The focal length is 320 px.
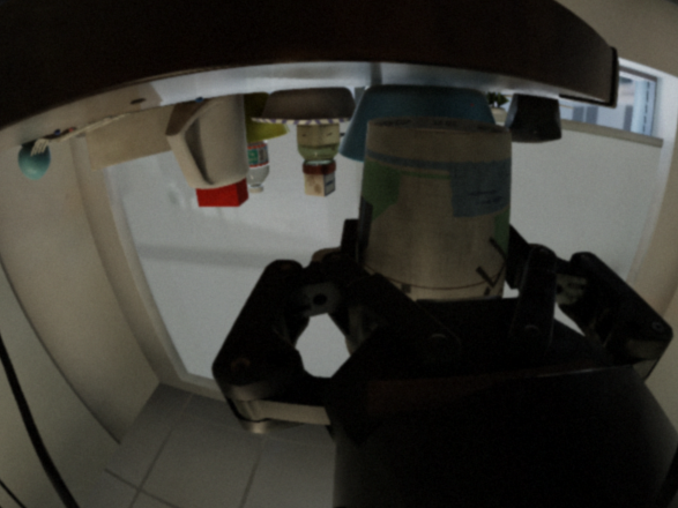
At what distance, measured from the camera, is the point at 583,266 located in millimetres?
102

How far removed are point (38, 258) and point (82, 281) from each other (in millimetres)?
319

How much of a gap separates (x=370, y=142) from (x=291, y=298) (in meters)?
0.066

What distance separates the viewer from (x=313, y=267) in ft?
0.418

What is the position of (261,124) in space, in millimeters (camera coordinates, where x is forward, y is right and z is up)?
(414, -110, 176)

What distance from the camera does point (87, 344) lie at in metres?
1.395

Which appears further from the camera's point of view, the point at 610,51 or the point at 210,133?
the point at 210,133

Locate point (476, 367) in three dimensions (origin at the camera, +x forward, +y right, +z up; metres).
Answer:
(0.072, 0.033, -0.029)

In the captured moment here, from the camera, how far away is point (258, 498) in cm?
132.0

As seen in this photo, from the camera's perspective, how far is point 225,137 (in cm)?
32.3

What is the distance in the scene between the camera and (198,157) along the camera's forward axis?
32.2cm

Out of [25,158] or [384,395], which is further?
[25,158]

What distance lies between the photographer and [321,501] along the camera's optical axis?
1.307 meters

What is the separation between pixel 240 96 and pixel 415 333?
342 mm

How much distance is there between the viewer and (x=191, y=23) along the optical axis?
0.121 feet

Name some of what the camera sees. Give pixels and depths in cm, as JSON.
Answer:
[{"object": "patterned paper bowl", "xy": [291, 113], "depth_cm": 33.3}, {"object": "beige pitcher", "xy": [199, 135], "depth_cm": 31.1}]

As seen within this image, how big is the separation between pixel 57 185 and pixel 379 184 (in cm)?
180.4
